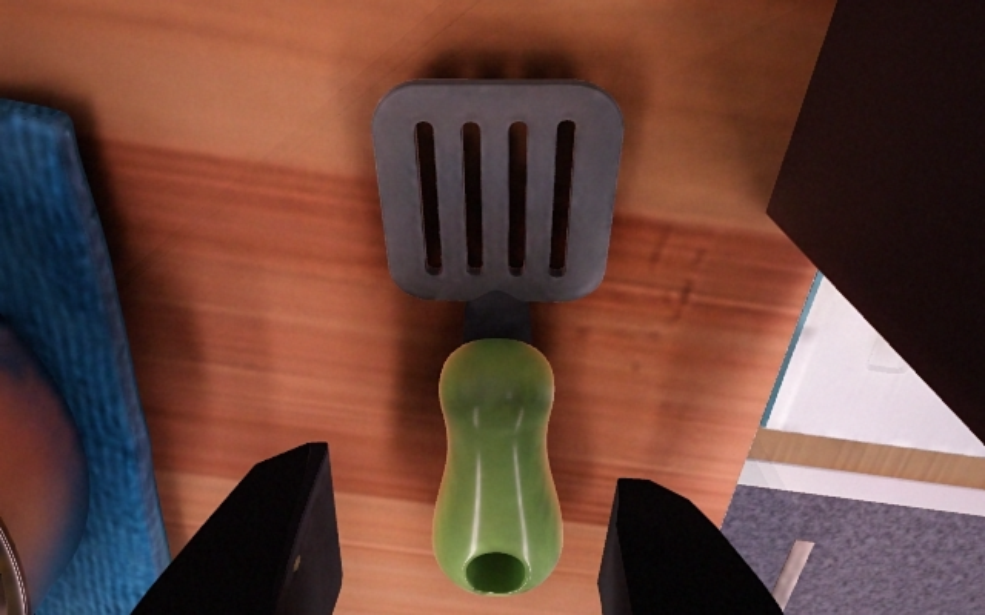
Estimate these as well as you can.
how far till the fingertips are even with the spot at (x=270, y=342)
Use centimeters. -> 2.0 cm
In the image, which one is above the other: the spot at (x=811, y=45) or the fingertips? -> The spot at (x=811, y=45)
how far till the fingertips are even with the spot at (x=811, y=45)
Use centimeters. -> 1.8 cm
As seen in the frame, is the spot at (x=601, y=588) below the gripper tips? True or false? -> True
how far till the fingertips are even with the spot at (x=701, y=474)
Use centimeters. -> 1.9 cm
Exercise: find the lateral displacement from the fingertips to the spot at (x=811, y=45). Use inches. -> 1.8 in to the right
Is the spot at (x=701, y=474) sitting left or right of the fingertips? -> Right
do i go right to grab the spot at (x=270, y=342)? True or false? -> False
